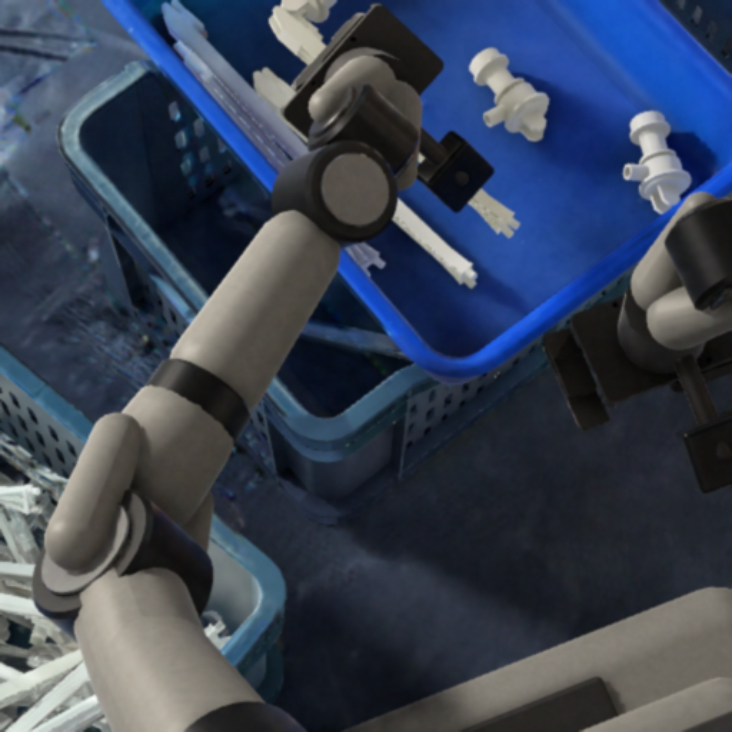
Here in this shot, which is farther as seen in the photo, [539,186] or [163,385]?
[539,186]

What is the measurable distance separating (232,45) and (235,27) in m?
0.015

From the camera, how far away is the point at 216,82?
1.712 m

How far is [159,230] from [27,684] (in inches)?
17.43

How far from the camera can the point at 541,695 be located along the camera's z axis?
1610mm

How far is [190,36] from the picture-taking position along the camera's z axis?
1.722m

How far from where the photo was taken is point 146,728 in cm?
112.6

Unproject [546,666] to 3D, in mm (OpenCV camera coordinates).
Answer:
(131, 218, 1624)

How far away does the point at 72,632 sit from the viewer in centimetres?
125.4

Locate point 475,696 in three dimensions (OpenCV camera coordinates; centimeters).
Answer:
(7.9, 23.9, 161.6)

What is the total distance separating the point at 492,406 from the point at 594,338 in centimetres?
45.6

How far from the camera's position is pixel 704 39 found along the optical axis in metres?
1.828

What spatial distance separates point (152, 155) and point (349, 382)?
25.5 centimetres

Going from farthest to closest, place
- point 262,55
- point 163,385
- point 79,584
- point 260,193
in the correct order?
point 260,193
point 262,55
point 163,385
point 79,584

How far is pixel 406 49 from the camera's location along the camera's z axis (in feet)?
5.031

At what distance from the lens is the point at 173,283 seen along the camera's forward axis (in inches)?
64.95

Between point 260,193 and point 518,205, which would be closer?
point 518,205
